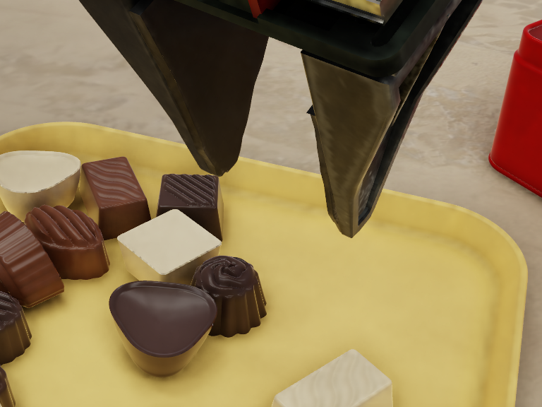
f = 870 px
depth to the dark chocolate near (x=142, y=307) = 0.28 m
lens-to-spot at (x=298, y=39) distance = 0.18 m
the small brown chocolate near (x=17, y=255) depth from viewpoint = 0.29 m
